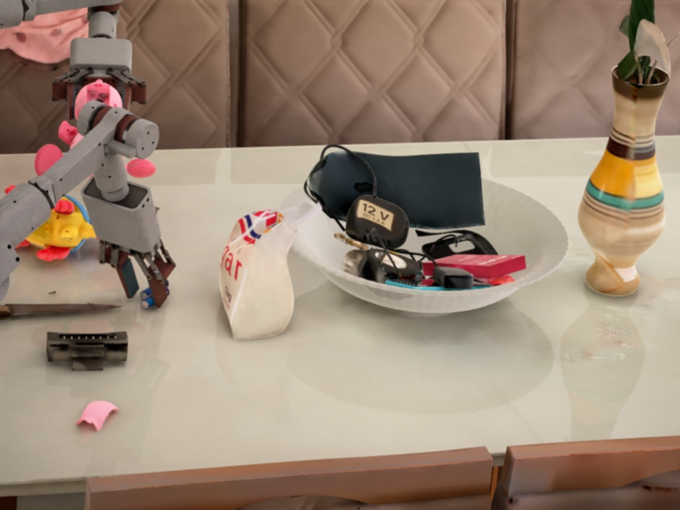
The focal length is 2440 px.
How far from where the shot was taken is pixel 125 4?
3784 millimetres

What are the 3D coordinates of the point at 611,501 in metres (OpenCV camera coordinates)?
(0.288, 0.262, 2.586)

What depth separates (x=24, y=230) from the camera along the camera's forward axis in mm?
2783

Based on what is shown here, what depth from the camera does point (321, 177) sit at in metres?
3.338

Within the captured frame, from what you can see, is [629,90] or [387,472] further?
[629,90]

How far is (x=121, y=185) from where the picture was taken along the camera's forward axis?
3003 millimetres

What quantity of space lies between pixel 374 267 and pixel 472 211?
0.247 m

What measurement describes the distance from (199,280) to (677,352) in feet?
2.093

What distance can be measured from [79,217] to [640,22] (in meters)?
0.785

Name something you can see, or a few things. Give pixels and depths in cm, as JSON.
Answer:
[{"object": "striped vase", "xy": [632, 214], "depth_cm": 322.4}, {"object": "white sugar bag", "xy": [257, 299], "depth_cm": 310.1}, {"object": "knife", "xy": [51, 308], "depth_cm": 313.1}]

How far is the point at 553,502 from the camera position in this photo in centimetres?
256.6

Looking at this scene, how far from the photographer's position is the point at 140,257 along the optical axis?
309.0 centimetres

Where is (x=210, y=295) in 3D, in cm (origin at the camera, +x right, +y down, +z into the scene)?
(-17.1, 5.4, 321.3)

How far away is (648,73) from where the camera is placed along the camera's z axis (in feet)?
10.584

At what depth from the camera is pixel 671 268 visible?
3392 millimetres

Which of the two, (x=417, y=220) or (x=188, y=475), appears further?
(x=417, y=220)

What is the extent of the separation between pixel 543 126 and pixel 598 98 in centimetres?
10.2

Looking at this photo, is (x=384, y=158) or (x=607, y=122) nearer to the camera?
(x=384, y=158)
